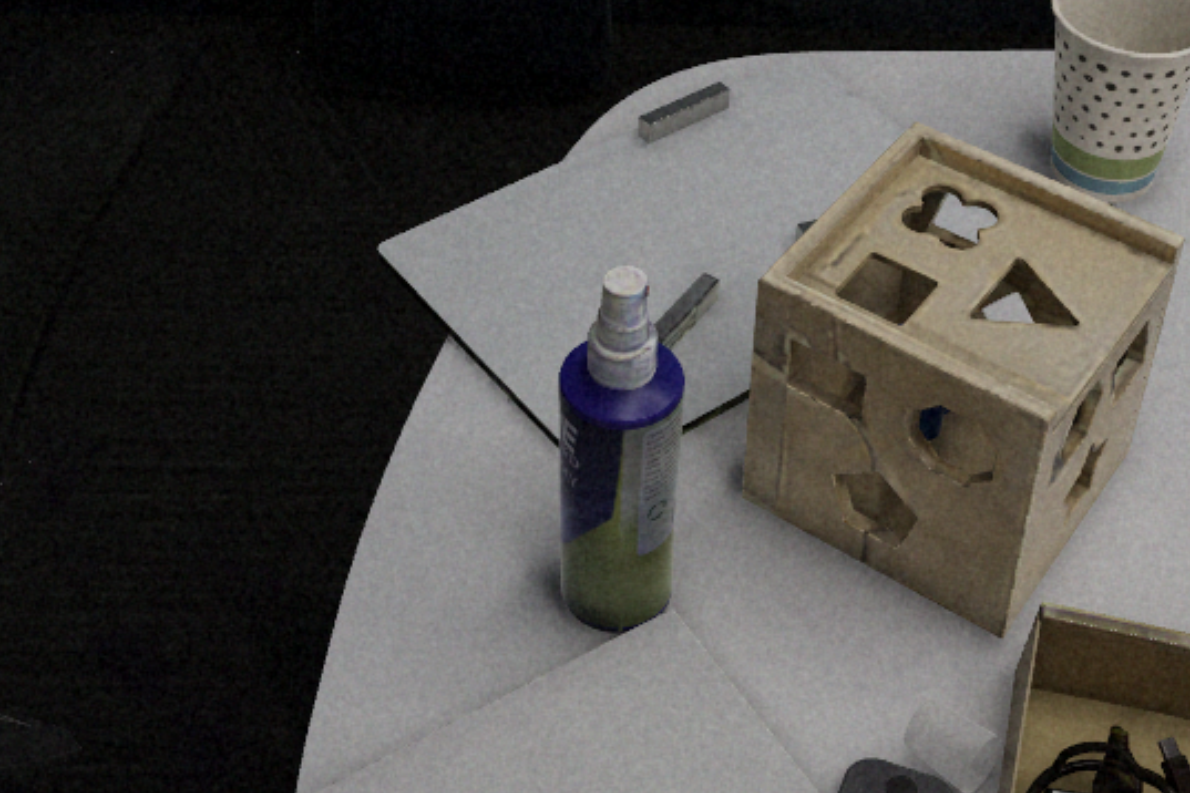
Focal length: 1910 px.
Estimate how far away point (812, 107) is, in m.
1.14
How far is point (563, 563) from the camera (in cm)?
83.5
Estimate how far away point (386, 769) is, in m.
0.78
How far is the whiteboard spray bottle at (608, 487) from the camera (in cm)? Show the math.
Real span ≈ 4.9 cm
Edge pixels: (558, 487), (675, 487)
Span in the image = 675 − 558 = 117 px
Depth = focal length × real span ÷ span in the image = 1910 × 4.9 ÷ 117 = 80.0 cm
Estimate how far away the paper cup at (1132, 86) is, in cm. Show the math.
Real span ≈ 7.4 cm
Edge pixels: (1055, 54), (1180, 106)
Span in the image = √((1180 − 1055)² + (106 − 54)²) = 135 px
Depth = focal length × real span ÷ span in the image = 1910 × 7.4 ÷ 135 = 104.7 cm
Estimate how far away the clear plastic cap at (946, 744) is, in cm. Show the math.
Real span ≈ 4.1 cm
Edge pixels: (909, 722), (990, 770)
Span in the image = √((990 − 909)² + (770 − 722)²) = 94 px
Depth = focal length × real span ÷ span in the image = 1910 × 4.1 ÷ 94 = 83.3 cm
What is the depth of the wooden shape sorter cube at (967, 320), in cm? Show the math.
Real span ≈ 19.5 cm
Edge pixels: (842, 551), (1046, 177)
Span in the image = √((1046 − 842)² + (551 − 177)²) = 426 px
Depth = focal length × real span ÷ span in the image = 1910 × 19.5 ÷ 426 = 87.4 cm
